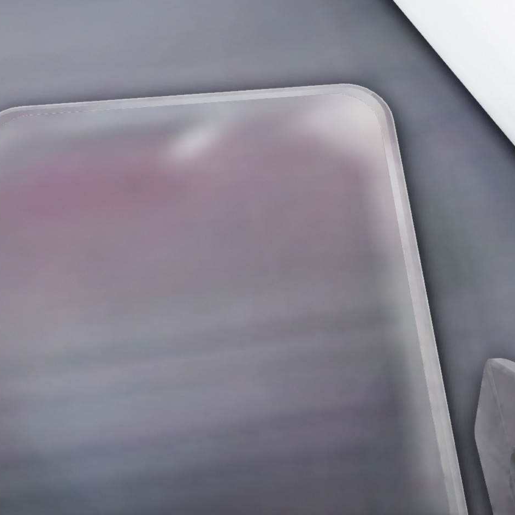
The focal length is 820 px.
Is the tool tip closer to the spot at (x=431, y=29) or the spot at (x=172, y=256)?

The spot at (x=172, y=256)

How much space is there between your fingertips and the spot at (x=151, y=71)?

7.8cm

